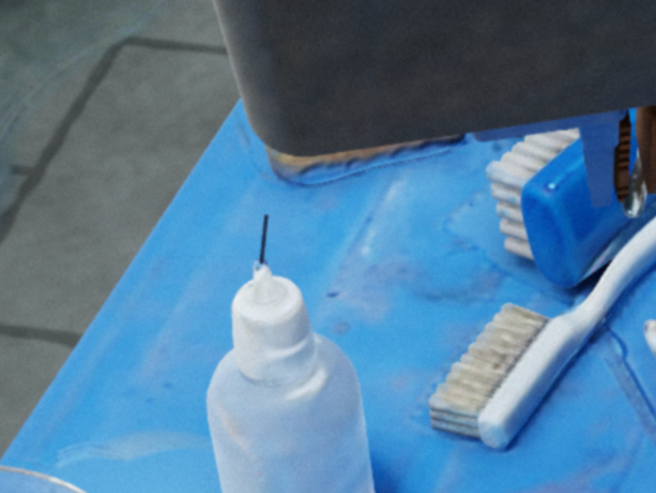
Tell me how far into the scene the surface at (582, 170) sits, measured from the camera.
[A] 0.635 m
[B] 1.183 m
[A]

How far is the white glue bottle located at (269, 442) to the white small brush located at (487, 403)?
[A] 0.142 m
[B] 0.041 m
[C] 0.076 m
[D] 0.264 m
[C]

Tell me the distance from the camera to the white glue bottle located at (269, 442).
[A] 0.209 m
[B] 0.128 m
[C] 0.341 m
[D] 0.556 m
[D]

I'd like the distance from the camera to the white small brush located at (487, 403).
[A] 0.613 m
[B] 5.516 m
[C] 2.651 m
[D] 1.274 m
[A]

